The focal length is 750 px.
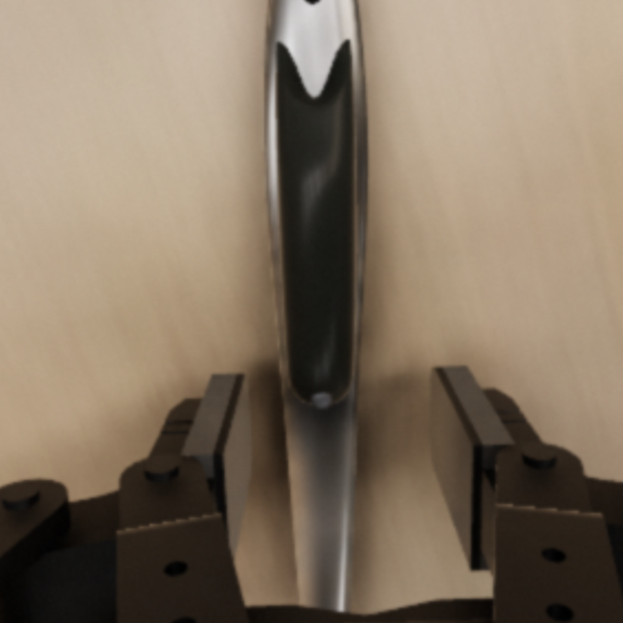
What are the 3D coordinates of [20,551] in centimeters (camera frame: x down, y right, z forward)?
(2.9, -3.6, 9.6)

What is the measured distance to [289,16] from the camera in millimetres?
138

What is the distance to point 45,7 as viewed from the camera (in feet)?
0.47

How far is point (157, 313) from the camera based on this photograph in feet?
0.53

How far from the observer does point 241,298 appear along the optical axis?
0.16m

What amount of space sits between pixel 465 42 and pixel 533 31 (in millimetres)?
14

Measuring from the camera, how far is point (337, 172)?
13.7 cm

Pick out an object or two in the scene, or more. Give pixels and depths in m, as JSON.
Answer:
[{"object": "silver ladle", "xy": [318, 254], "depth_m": 0.139}]

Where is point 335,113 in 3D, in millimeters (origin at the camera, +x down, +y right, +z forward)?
(-37, 4, 136)

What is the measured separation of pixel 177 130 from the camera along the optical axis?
15.1 centimetres

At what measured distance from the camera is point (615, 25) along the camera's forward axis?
0.14 m

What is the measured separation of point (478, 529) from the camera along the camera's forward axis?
12.2cm
